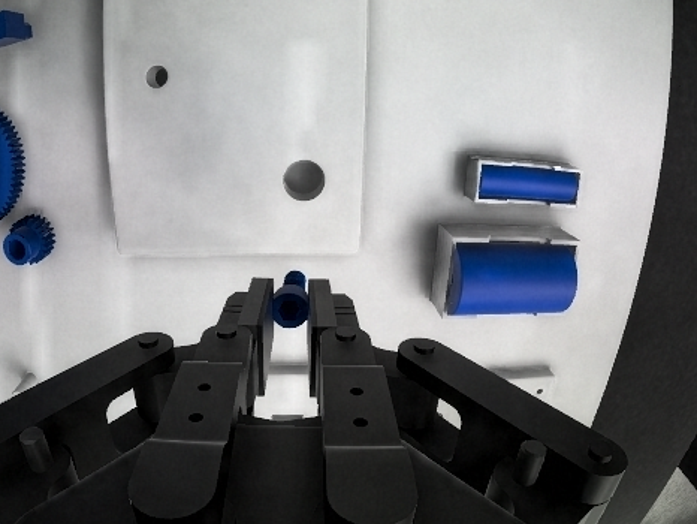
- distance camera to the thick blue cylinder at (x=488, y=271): 194 millimetres
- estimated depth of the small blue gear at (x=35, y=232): 183 millimetres
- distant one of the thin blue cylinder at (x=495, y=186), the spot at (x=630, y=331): The spot at (x=630, y=331)
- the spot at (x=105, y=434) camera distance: 87 millimetres
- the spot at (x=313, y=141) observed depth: 184 millimetres
